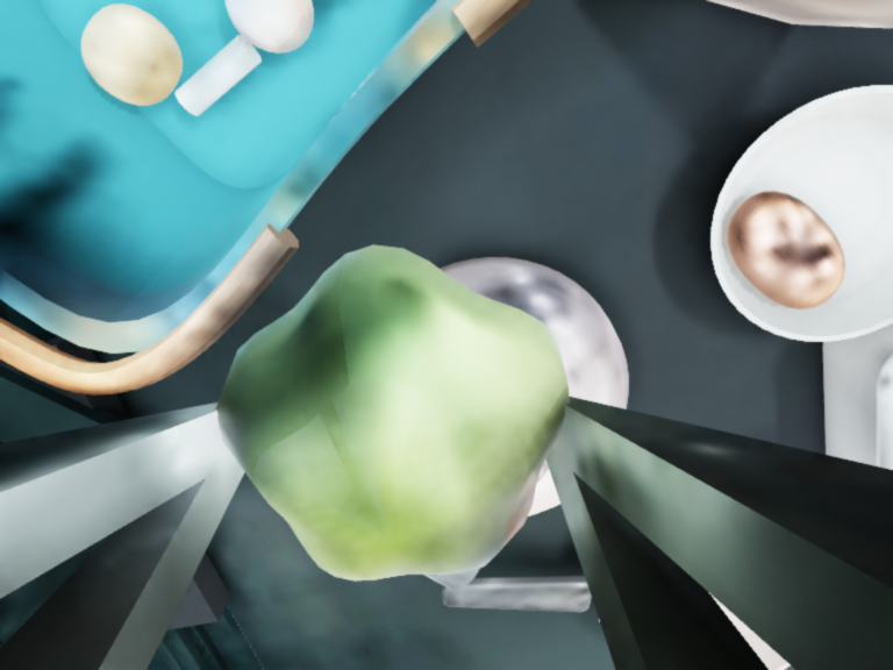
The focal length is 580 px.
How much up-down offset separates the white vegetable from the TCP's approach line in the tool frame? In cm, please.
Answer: up: 6 centimetres
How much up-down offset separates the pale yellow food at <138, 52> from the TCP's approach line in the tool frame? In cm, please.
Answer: up: 5 centimetres
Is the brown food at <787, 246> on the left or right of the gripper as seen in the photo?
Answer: right
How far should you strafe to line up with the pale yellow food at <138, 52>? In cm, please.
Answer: left: 11 centimetres
